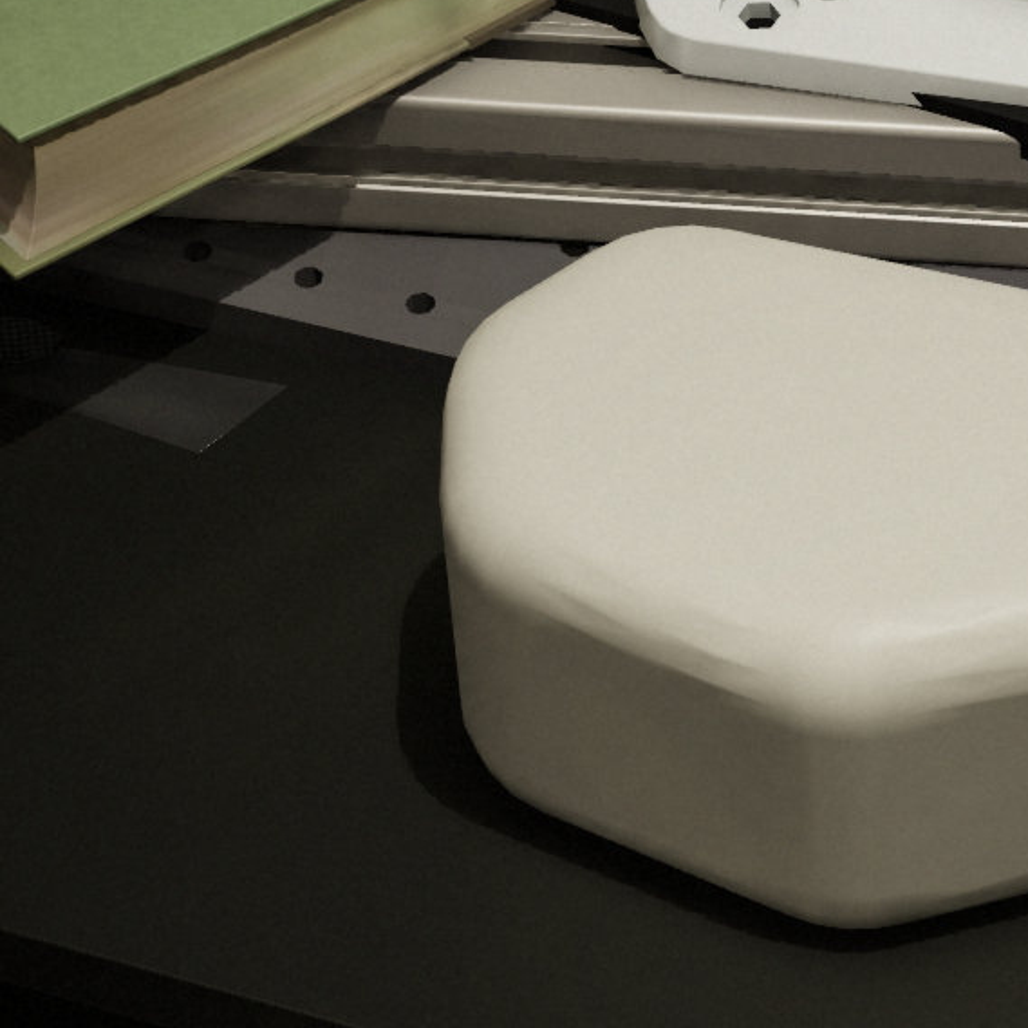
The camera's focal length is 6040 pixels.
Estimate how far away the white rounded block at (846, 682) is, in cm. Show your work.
Actual size ≈ 12.8 cm
Edge pixels: (799, 919), (930, 269)
Size in pixels = sqrt((930 - 799)^2 + (919 - 269)^2) = 663 px
Depth = focal length * actual size / size in pixels = 6040 * 12.8 / 663 = 116.6 cm
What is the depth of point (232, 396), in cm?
126.9
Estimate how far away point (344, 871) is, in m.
1.185
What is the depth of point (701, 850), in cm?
116.4
